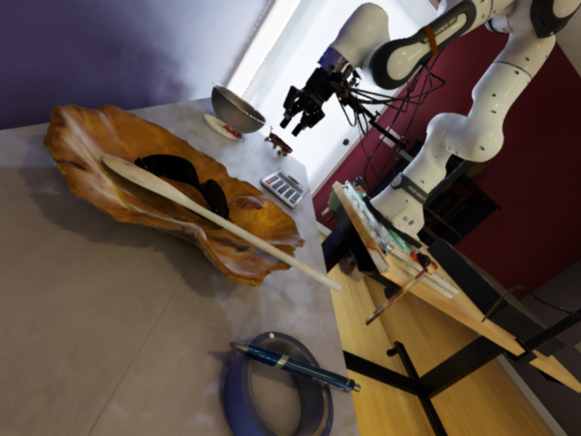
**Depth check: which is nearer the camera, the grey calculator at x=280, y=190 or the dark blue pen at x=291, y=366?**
The dark blue pen

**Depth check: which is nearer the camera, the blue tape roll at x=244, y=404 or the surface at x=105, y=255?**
The blue tape roll at x=244, y=404

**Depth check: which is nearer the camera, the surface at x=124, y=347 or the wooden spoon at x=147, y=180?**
The surface at x=124, y=347

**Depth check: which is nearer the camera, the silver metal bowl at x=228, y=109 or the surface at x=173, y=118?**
The surface at x=173, y=118

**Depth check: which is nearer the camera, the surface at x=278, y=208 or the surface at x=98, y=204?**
The surface at x=98, y=204

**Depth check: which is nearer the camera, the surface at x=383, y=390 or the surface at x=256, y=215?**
The surface at x=256, y=215

